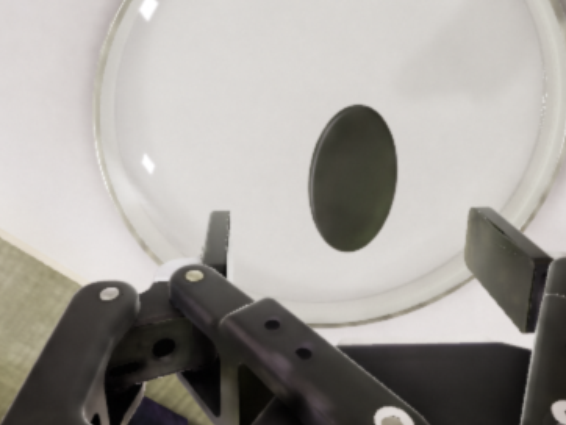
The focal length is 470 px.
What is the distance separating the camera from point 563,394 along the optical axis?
0.079 meters

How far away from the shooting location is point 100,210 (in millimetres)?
261

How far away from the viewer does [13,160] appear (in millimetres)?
243

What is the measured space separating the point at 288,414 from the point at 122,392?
4.9 centimetres

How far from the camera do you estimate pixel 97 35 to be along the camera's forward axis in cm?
21.3

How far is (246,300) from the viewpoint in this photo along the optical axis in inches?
4.17

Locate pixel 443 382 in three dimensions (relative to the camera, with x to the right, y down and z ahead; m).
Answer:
(0.027, 0.028, 0.090)

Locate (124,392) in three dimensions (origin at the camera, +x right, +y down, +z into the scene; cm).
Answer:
(-3.6, 3.9, 11.4)

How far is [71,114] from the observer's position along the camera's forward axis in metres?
0.232

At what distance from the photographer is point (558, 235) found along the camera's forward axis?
0.937ft

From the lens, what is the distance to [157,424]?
3.088 feet

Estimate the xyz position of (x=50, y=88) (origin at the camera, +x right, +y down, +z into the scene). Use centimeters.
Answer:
(-11.6, -6.3, 22.4)

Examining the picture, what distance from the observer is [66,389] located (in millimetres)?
83

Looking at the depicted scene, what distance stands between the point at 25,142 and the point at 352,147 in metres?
0.171
